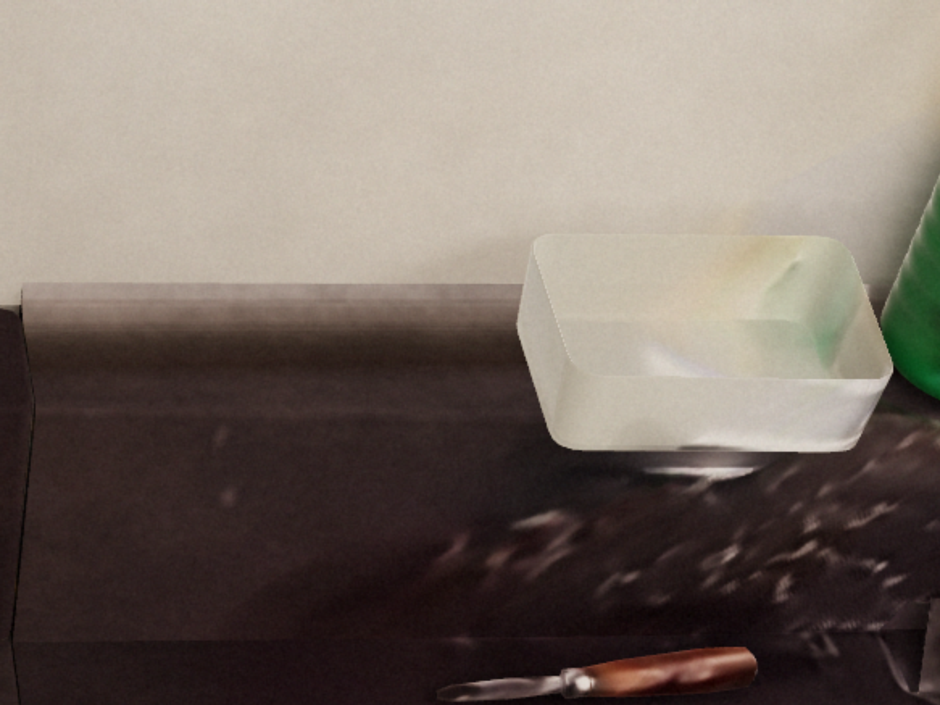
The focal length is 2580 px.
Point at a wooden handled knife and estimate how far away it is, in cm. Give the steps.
Position in the image: (595, 681)
Opposite edges: (443, 688), (757, 667)
Size in the image = sqrt((757 - 443)^2 + (688 - 667)^2) = 315 px
Real size: about 15.6 cm
Distance = focal length * real size / size in the image = 2580 * 15.6 / 315 = 127.8 cm
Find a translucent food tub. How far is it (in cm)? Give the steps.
Position in the image: (787, 342)
Opposite edges: (521, 342), (885, 342)
Size in the image = 885 - 521 = 364 px
Real size: about 16.6 cm
Distance = focal length * real size / size in the image = 2580 * 16.6 / 364 = 117.7 cm
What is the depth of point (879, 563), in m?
1.287
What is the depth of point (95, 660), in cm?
119.2
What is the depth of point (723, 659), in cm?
125.4
